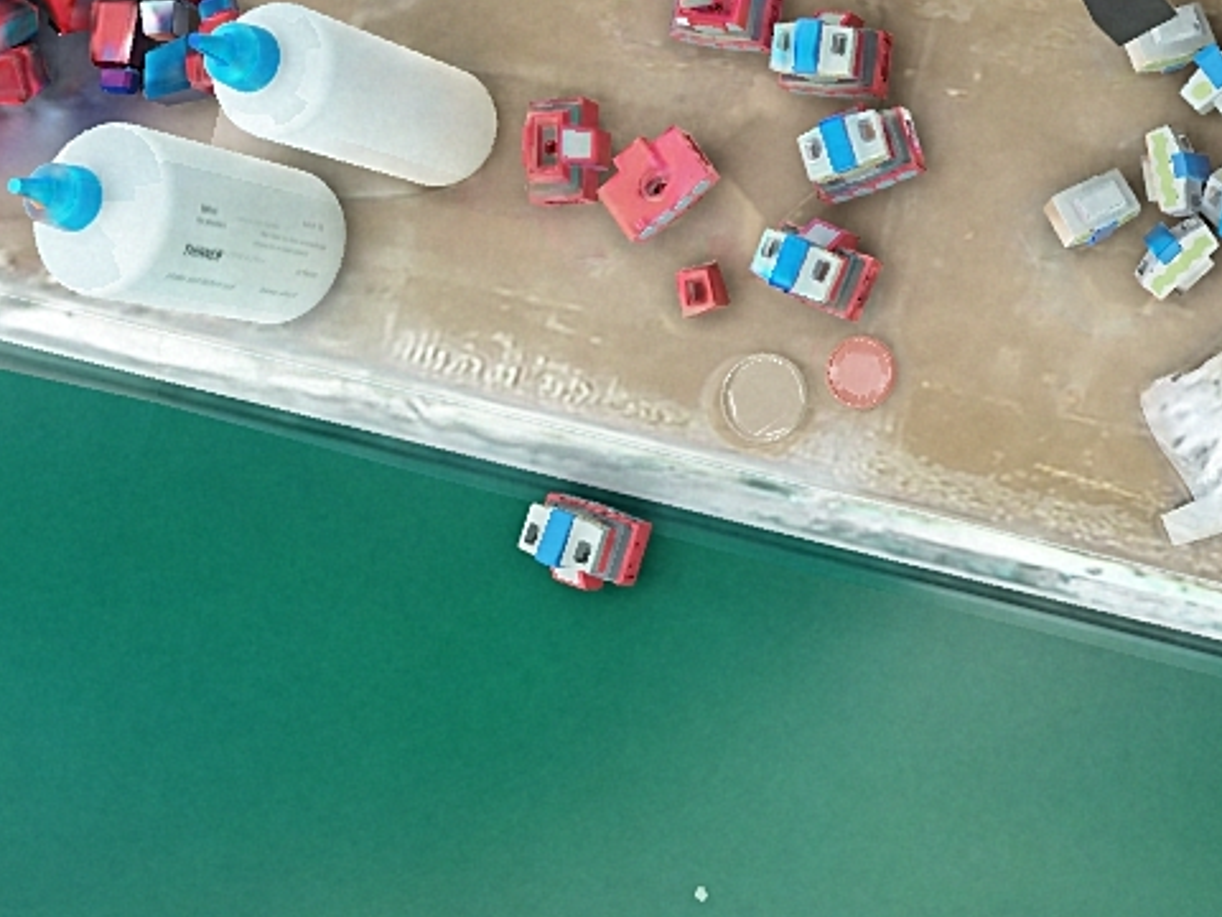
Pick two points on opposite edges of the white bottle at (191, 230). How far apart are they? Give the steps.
Physical size ≈ 7.4 cm
Edge pixels: (171, 307), (214, 148)
Apparent size = sqrt((214 - 171)^2 + (307 - 148)^2) = 165 px
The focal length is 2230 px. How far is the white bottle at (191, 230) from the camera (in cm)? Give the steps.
Distance from the camera = focal length * physical size / apparent size = 2230 * 7.4 / 165 = 100.0 cm
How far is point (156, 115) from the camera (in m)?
1.137
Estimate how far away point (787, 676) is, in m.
0.998
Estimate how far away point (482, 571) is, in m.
1.051
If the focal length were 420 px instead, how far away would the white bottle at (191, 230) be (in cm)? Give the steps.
Distance from the camera = focal length * physical size / apparent size = 420 * 7.4 / 165 = 18.8 cm
